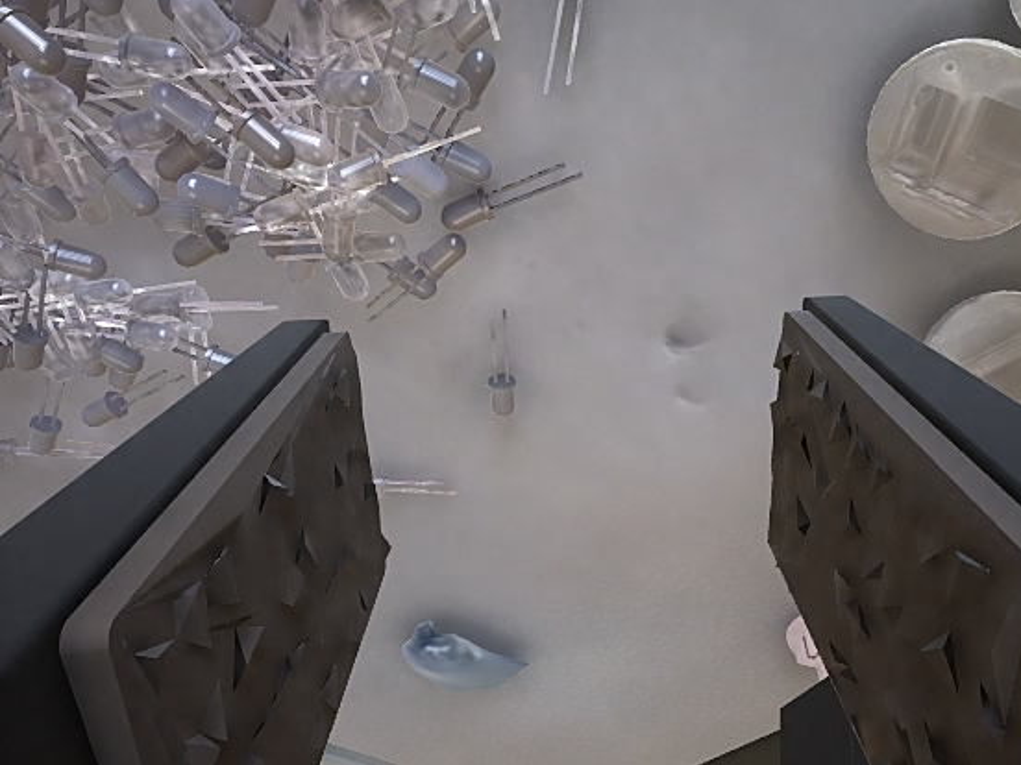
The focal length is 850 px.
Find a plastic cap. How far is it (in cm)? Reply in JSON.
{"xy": [990, 117], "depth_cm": 13.7}
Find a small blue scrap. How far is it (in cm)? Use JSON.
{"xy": [457, 664], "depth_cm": 24.3}
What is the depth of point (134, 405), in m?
0.179
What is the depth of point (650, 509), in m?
0.213
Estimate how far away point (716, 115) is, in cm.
13.8
